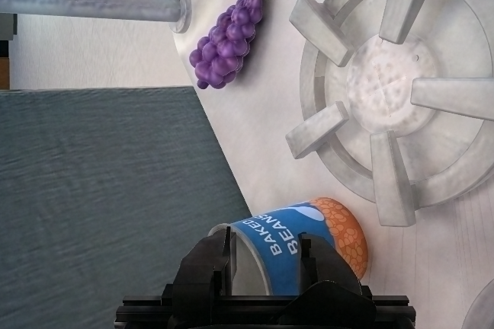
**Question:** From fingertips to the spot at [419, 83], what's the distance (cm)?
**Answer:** 10.2cm

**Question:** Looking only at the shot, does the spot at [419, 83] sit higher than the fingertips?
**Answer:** yes

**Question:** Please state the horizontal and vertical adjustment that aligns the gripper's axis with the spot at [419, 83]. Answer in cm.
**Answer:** 6.8cm right / 7.3cm up

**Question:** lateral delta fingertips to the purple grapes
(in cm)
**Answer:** 3.4cm left

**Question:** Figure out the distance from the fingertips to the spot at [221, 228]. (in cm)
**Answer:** 5.1cm

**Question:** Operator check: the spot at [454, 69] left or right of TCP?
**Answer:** right

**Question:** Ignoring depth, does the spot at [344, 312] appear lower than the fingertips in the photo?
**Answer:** yes

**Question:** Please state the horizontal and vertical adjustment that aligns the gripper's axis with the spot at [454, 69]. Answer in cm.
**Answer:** 8.7cm right / 7.9cm up

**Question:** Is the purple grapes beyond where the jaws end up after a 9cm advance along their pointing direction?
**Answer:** yes

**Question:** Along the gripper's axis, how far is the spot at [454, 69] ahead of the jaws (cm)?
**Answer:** 2.7cm

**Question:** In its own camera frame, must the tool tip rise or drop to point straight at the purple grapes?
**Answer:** up

